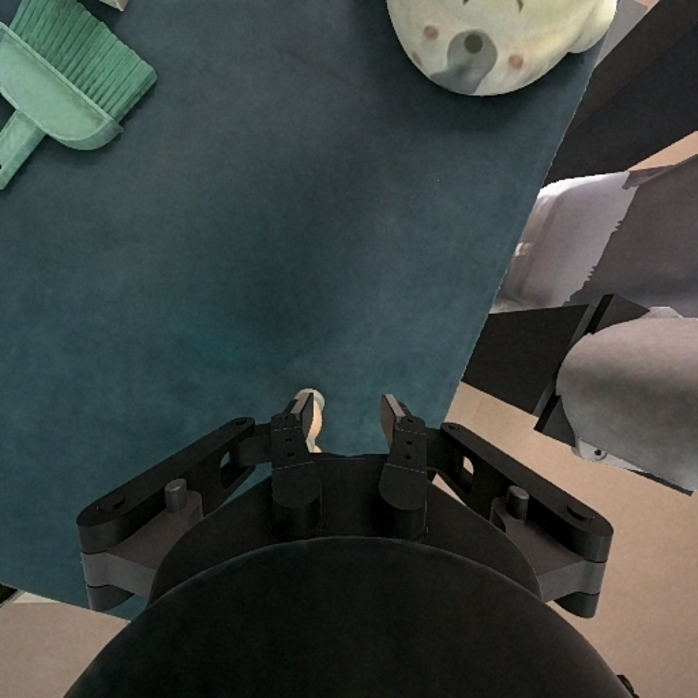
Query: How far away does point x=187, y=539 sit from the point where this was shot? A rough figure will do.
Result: 5 cm.
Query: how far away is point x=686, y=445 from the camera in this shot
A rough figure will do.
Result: 17 cm.
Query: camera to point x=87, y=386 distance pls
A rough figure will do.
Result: 25 cm.
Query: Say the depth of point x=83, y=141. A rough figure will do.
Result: 21 cm.
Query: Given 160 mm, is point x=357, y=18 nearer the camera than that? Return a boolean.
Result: False
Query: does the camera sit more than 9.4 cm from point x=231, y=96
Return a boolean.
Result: True
